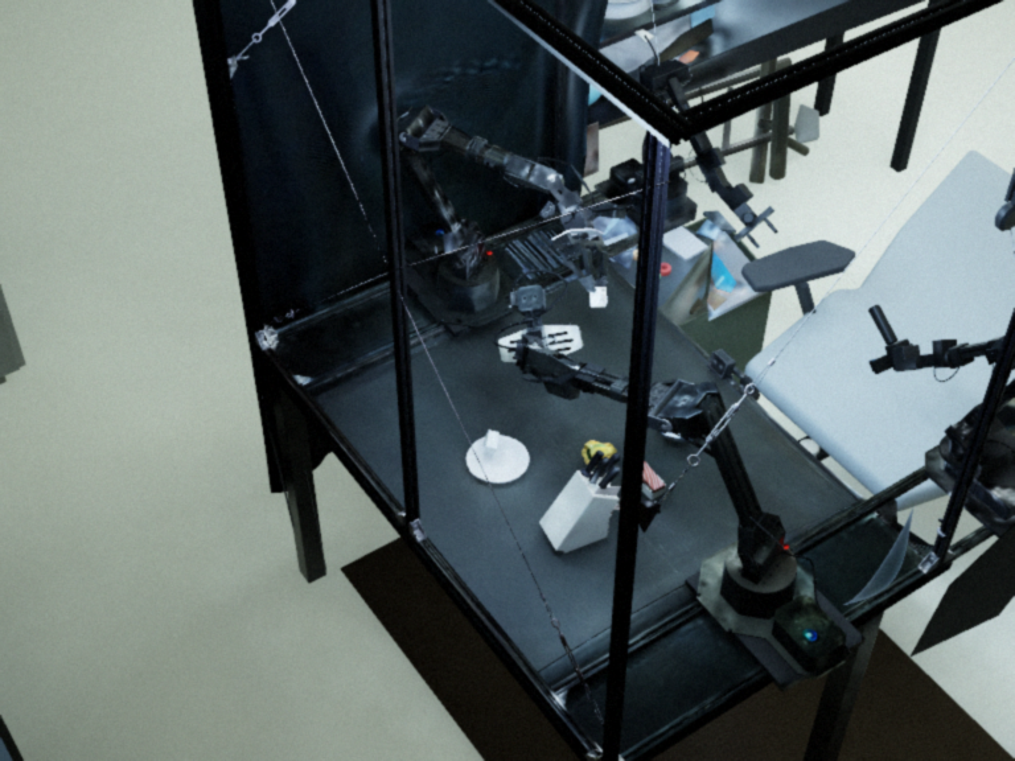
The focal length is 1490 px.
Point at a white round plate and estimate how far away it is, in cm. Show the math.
Position in the image: (513, 456)
Edge pixels: (466, 459), (529, 459)
Apparent size = 529 - 466 = 63 px
True size: about 12.2 cm
Depth = focal length * true size / apparent size = 1490 * 12.2 / 63 = 288.5 cm
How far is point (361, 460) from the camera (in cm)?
286.9
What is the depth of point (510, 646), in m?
2.580
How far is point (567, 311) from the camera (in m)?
3.193
